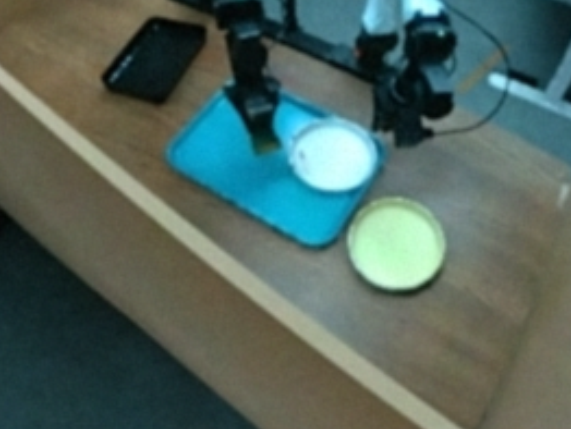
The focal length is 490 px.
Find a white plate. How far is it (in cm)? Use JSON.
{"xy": [327, 166], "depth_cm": 101.4}
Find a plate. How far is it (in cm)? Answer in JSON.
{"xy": [397, 240], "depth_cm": 90.8}
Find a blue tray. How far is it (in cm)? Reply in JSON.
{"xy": [293, 212], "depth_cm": 96.5}
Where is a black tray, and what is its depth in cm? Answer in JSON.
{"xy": [149, 70], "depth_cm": 119.9}
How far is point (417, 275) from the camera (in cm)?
86.9
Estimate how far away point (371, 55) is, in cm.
107.9
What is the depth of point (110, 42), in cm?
128.5
